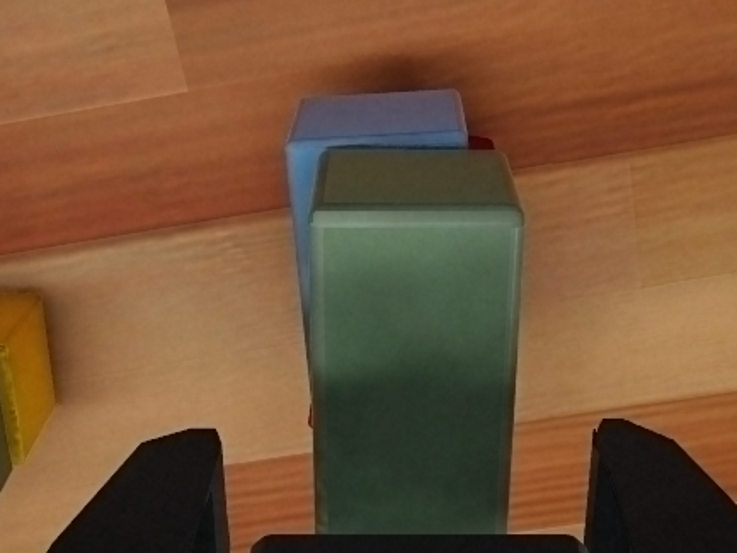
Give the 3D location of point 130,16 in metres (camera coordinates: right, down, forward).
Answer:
(-0.048, -0.052, 0.234)

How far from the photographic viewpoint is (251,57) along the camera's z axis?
23.6cm

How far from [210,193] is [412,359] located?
0.10 meters

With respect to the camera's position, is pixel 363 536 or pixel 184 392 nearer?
pixel 363 536

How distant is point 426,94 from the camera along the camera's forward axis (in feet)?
0.67

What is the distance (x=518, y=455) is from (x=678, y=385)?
1.60 inches

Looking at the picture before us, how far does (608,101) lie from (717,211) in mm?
35

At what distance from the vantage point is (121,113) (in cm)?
24.2

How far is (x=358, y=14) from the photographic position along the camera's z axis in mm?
232

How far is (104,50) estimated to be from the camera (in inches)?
9.31

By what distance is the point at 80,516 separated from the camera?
0.463ft

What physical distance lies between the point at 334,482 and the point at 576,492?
0.393ft

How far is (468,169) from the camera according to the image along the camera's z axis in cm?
17.0

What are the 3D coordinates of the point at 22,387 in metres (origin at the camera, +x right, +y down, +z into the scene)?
(-0.073, 0.023, 0.244)

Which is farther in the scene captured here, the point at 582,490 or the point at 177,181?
the point at 582,490

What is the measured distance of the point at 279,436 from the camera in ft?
0.89

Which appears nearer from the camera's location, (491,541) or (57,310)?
(491,541)

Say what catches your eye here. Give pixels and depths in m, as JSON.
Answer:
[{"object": "green block", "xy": [373, 222], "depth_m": 0.155}]
